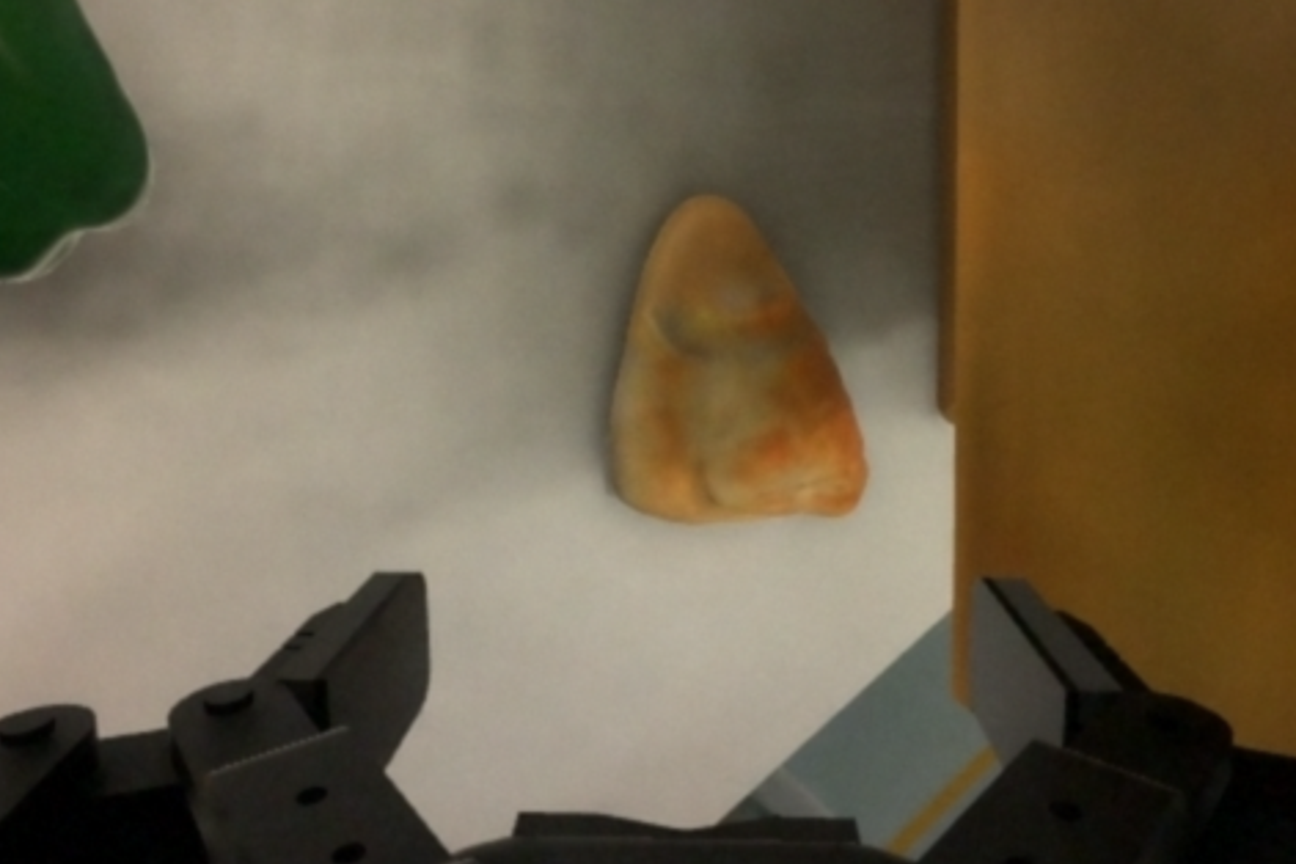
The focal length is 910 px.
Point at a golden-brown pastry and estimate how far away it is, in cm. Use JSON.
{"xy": [760, 364], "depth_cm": 32.6}
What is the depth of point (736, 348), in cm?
32.2
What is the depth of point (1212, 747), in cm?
9.1
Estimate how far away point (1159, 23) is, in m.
0.146
